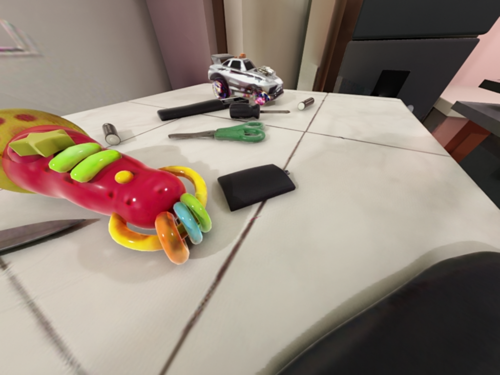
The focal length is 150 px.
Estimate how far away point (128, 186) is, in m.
0.08
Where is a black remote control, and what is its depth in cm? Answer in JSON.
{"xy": [163, 114], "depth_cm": 24.5}
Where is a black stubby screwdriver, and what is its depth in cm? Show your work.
Location: (254, 112)
Endpoints: (229, 111), (290, 111)
Size in the image = 290 - 229 = 61 px
Actual size: about 9.8 cm
Depth = focal length * actual size / size in the image = 150 * 9.8 / 61 = 24.1 cm
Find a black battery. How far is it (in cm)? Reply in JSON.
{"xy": [106, 127], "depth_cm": 19.2}
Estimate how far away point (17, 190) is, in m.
0.10
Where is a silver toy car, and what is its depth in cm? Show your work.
Location: (239, 75)
Endpoints: (208, 73), (283, 84)
Size in the image = sqrt((283 - 208)^2 + (84 - 73)^2) = 76 px
Actual size: about 16.3 cm
Depth = focal length * actual size / size in the image = 150 * 16.3 / 76 = 32.2 cm
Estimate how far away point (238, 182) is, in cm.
12.0
